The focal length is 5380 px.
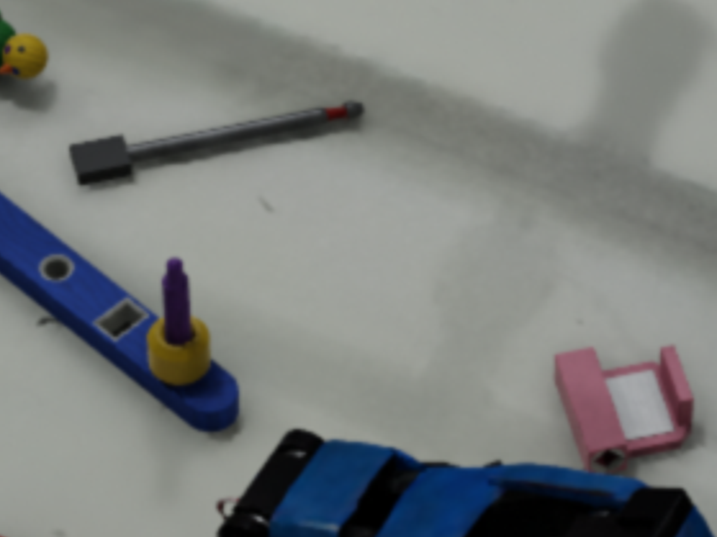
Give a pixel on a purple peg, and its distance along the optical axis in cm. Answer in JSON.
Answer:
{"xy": [173, 296], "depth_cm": 221.3}

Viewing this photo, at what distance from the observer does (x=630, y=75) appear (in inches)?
93.66

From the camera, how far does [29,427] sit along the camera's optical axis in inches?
88.74

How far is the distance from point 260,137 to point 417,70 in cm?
8.0

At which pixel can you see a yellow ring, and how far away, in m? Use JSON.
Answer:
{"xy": [163, 353], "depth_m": 2.235}

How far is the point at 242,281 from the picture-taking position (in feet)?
7.561

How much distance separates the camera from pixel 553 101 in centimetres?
237.0

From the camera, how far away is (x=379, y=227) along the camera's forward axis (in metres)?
2.323

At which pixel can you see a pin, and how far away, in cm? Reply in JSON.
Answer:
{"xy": [109, 165], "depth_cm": 233.6}

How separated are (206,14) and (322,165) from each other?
0.341 ft

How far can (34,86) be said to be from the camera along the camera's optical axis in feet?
7.801

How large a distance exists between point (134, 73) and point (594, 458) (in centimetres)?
30.1

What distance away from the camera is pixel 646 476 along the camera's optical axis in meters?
2.235

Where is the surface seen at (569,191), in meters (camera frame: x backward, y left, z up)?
(-2.336, -0.091, 0.033)

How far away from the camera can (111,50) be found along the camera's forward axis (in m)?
2.391

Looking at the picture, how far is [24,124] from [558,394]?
277 mm

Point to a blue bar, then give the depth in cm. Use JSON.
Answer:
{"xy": [6, 247], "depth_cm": 229.9}

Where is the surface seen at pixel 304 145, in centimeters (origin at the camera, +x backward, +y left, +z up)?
(-235.4, 2.4, 5.4)
